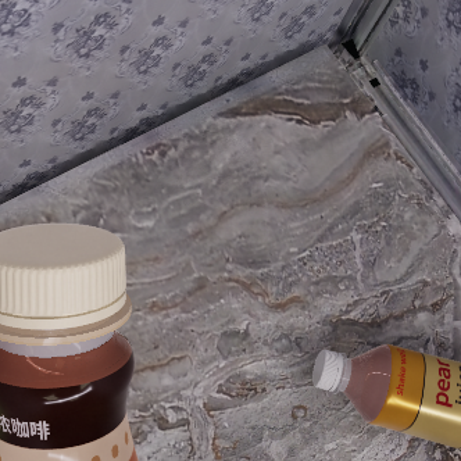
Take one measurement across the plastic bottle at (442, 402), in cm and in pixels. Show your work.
True size ≈ 6.5 cm
Endpoints: (433, 441), (453, 359)
Size in the image = √((453 − 433)² + (441 − 359)²) = 84 px
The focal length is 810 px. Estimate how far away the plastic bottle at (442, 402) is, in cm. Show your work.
Depth = focal length × true size ÷ size in the image = 810 × 6.5 ÷ 84 = 62.7 cm
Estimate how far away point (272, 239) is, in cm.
71.4
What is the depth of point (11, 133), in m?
0.627
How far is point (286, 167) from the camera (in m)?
0.744
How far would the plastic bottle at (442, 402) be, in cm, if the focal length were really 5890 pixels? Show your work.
Depth = focal length × true size ÷ size in the image = 5890 × 6.5 ÷ 84 = 455.8 cm
